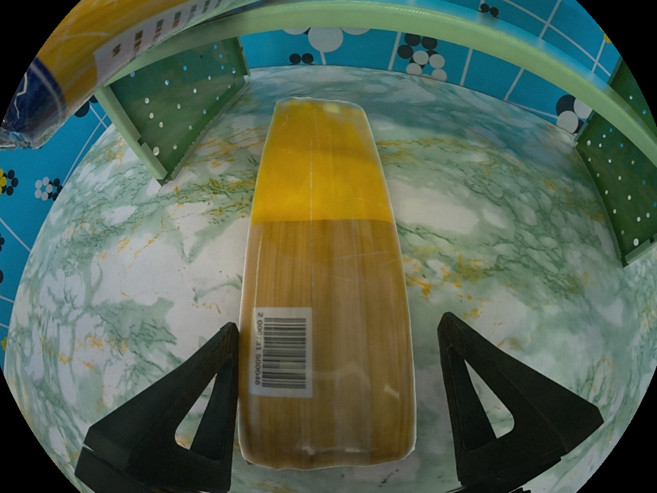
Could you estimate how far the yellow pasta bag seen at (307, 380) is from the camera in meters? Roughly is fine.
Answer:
Maybe 0.09 m.
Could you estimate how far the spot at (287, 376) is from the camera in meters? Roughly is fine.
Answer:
Maybe 0.09 m.
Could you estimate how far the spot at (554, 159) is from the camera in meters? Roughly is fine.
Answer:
Maybe 0.19 m.
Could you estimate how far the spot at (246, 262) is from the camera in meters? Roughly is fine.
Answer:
Maybe 0.12 m.
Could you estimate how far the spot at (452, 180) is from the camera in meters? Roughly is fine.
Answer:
Maybe 0.17 m.
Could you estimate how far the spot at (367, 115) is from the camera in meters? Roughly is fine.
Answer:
Maybe 0.21 m.
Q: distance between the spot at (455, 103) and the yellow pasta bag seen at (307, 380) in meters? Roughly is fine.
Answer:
Somewhere around 0.32 m.
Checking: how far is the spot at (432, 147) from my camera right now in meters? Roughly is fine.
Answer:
That's 0.19 m.
